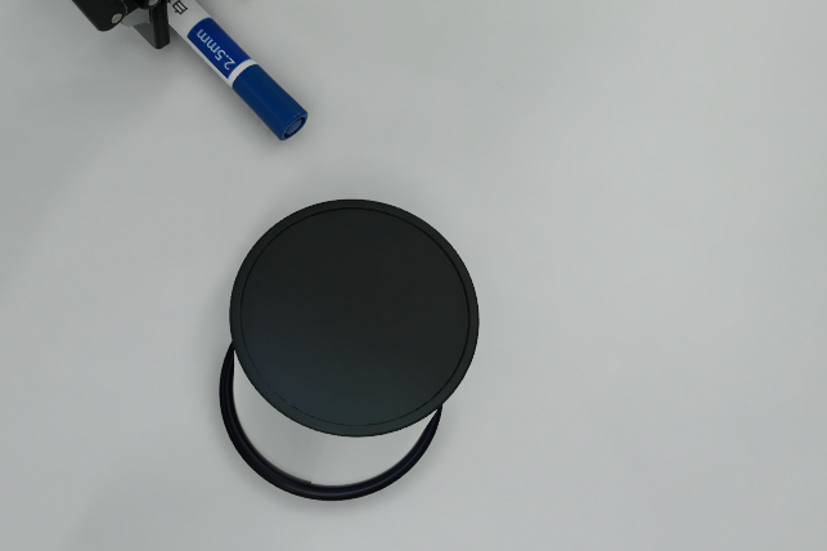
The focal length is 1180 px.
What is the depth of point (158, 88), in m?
0.522
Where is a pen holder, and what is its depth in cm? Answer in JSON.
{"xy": [336, 307], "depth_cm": 39.4}
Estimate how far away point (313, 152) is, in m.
0.525
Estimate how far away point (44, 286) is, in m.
0.478
